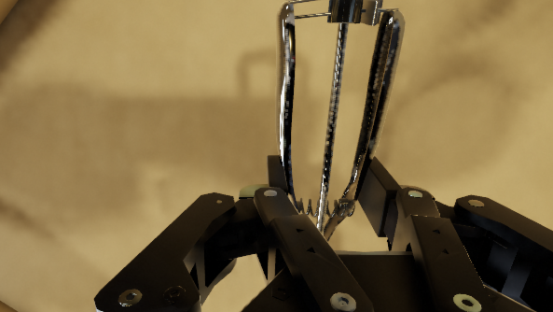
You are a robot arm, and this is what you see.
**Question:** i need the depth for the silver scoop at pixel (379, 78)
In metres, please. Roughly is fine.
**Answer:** It's 0.15 metres away.

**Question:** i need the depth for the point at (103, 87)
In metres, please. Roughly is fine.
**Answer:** It's 0.24 metres away.

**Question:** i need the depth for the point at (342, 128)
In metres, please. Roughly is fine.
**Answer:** It's 0.26 metres away.

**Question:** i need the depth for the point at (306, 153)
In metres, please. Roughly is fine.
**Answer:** It's 0.27 metres away.

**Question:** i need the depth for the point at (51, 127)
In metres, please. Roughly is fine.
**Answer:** It's 0.25 metres away.

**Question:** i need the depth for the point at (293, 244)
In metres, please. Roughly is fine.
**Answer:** It's 0.09 metres away.

